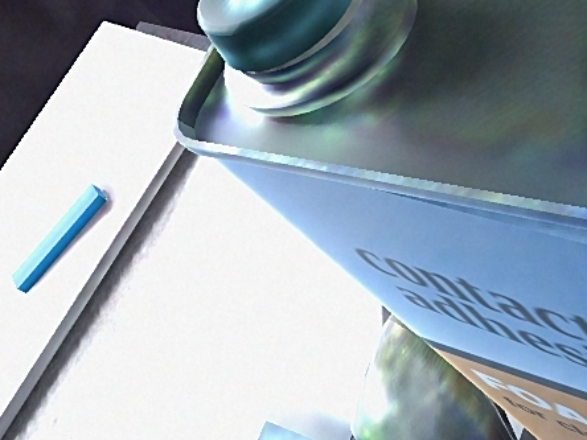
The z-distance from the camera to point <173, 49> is seventy-seven centimetres.
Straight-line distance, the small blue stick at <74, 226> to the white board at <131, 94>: fourteen centimetres.
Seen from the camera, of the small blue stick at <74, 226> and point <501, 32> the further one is the small blue stick at <74, 226>.
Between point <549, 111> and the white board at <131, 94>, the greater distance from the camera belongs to the white board at <131, 94>.
